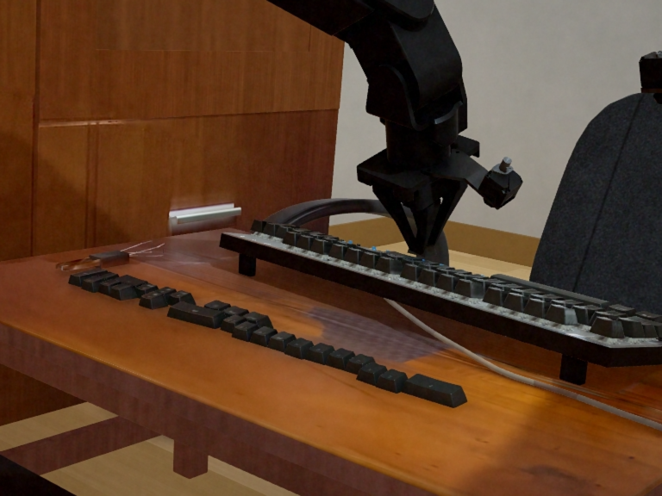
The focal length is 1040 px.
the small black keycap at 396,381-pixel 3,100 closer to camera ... the small black keycap at 396,381
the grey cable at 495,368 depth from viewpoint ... 76.5 cm
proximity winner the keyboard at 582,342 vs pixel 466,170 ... the keyboard at 582,342
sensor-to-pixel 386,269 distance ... 87.7 cm
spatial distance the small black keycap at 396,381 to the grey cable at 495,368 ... 9.3 cm
